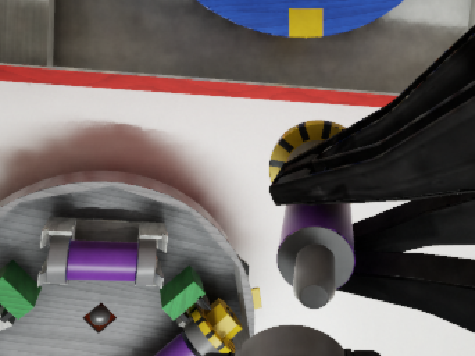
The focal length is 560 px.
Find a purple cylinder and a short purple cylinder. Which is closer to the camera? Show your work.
Purple cylinder: at (314, 276), depth ≈ 11.5 cm
Short purple cylinder: at (96, 262), depth ≈ 25.4 cm
Compare the depths: 11.5 < 25.4
Closer: purple cylinder
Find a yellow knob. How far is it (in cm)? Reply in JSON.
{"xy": [222, 321], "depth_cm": 27.6}
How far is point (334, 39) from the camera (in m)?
0.311
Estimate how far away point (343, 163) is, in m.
0.133
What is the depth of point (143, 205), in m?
0.283
